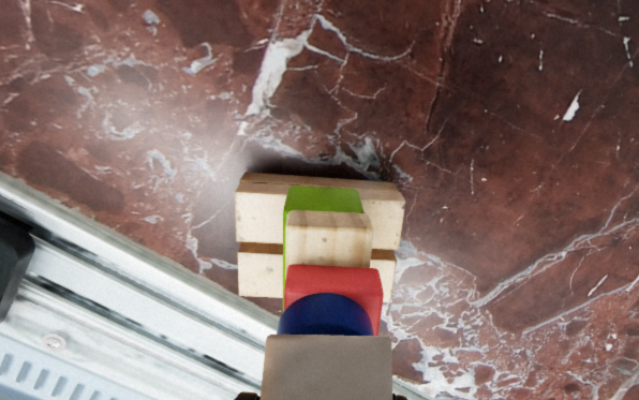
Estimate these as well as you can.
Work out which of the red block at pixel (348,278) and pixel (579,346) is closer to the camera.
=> The red block at pixel (348,278)
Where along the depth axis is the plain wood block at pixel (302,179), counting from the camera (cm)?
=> 18.8 cm
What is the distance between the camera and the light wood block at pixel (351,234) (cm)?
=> 12.4 cm
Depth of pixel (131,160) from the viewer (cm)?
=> 19.2 cm
